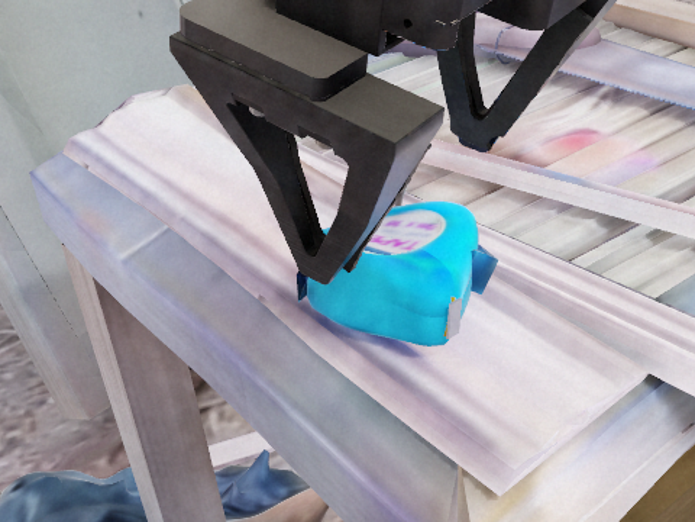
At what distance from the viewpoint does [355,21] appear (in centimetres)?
21.9

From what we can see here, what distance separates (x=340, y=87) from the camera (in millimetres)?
220

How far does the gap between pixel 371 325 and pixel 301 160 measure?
171mm

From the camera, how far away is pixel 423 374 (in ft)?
1.002

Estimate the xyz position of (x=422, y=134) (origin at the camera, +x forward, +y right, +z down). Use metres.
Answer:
(0.215, 0.017, -0.029)

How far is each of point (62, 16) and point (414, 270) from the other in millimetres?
624

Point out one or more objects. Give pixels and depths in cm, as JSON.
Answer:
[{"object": "pinkish wood strip", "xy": [523, 180], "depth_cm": 42.2}]

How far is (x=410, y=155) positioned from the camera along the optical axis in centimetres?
22.0

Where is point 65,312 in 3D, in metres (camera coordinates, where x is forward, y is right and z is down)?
(0.799, -0.235, 0.043)

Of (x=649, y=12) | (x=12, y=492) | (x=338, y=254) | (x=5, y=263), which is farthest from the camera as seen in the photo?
(x=5, y=263)

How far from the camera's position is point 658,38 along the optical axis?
22.93 inches

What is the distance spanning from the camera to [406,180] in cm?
24.1

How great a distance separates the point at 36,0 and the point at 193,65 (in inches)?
24.99

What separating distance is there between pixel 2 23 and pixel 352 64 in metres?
0.644

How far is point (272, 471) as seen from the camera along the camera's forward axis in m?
0.770

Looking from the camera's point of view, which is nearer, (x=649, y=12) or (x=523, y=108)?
(x=523, y=108)

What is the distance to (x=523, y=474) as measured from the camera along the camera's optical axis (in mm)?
269

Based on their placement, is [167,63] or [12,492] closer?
[12,492]
